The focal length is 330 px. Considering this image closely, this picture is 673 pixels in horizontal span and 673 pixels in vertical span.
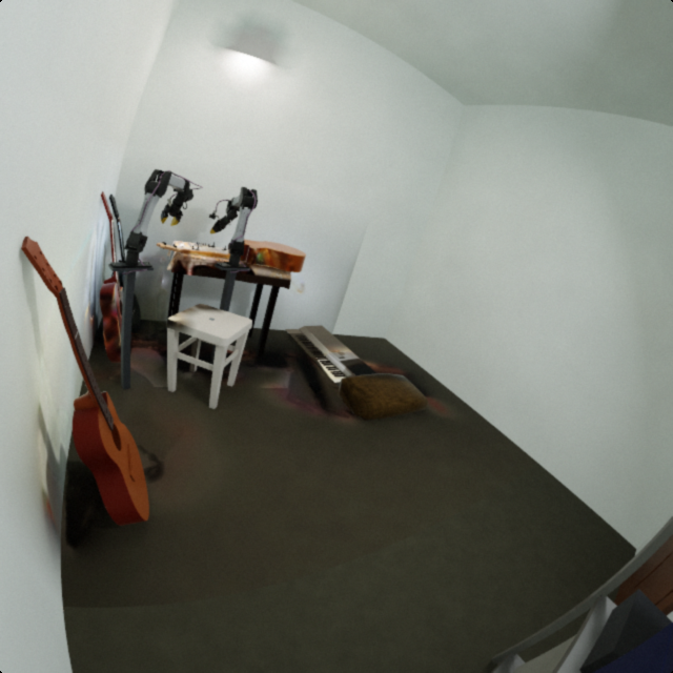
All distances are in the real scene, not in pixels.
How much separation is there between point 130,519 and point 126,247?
113.0cm

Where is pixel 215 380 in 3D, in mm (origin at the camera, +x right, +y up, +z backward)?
(-617, -222, -1573)

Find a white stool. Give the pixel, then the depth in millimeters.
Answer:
(199, 327), 1493 millimeters

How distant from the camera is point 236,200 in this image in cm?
178.5

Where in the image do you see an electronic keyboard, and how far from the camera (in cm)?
(330, 358), 254.6 cm

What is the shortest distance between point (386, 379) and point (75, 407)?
1963 millimetres

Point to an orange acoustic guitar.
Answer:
(257,252)

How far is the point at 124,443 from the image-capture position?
924mm

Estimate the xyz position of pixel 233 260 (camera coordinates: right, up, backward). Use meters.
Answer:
(-0.576, 0.428, -1.740)

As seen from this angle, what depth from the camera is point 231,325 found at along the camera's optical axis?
1.636 metres

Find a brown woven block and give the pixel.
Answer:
(381, 395)

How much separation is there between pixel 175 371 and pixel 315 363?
110.3 cm

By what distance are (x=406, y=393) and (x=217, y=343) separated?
4.412 feet

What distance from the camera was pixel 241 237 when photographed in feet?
5.645

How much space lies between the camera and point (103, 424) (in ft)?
2.484

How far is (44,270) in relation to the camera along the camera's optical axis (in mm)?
550

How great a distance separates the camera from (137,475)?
0.943 metres

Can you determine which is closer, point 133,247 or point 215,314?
point 133,247

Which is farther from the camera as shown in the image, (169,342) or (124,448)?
(169,342)

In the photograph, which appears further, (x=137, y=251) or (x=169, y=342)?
(x=169, y=342)

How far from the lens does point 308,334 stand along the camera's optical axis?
9.292 ft
